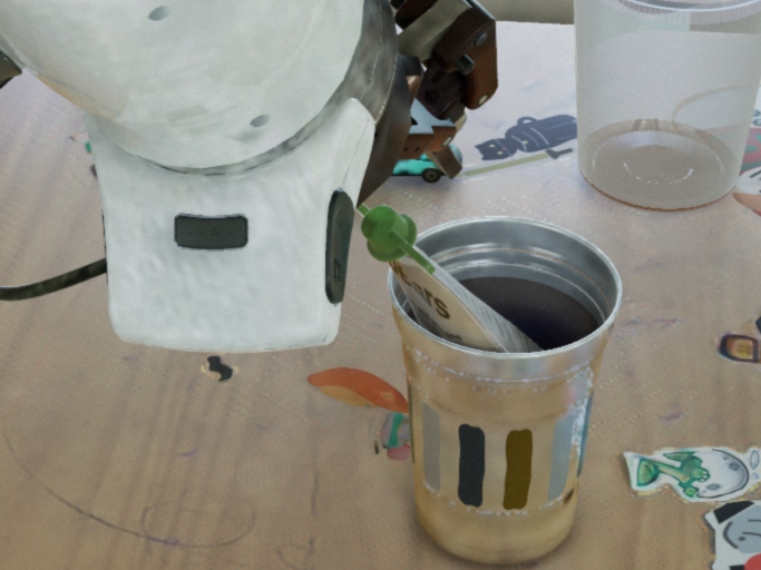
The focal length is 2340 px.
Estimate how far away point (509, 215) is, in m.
1.22
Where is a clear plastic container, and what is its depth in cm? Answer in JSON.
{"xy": [631, 49], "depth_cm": 116.1}
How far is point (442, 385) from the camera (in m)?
0.94
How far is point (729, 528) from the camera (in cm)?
101.6
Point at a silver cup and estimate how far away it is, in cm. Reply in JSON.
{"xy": [505, 429], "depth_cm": 94.3}
